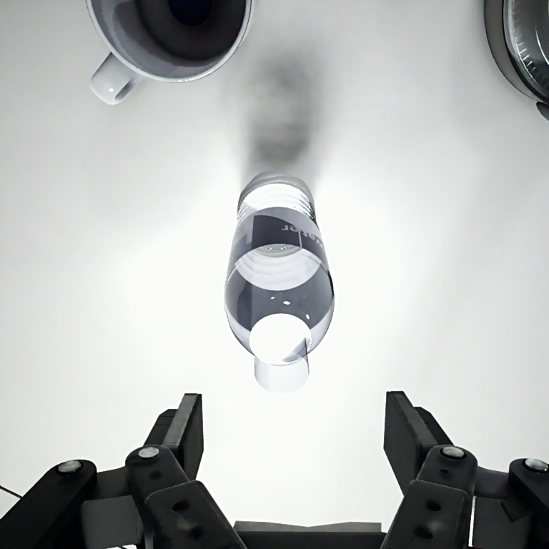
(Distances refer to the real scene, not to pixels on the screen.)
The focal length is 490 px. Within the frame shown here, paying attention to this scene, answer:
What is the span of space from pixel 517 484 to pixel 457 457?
0.047ft

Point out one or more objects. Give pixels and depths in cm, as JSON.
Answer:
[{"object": "clear water bottle", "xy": [264, 286], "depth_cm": 24.4}]

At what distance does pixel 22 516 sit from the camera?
0.11 meters

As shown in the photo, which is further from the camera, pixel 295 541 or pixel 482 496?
pixel 482 496

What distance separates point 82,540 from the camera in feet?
0.39

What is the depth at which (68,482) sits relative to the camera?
4.63 inches

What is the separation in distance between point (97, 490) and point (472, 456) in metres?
0.10

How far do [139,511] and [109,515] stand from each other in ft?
0.05

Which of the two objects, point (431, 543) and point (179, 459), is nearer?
point (431, 543)

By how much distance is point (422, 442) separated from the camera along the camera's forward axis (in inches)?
5.38

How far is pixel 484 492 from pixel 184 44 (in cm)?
34.2

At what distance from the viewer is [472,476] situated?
0.388 ft

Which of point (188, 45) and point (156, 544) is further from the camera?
point (188, 45)

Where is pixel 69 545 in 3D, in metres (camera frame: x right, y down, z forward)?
(-0.048, 0.063, 0.116)

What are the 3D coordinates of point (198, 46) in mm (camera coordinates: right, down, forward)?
(-55, -165, 356)

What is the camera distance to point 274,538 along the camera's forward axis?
9.9cm

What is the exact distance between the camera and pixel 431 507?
10.0cm

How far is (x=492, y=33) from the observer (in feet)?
1.13
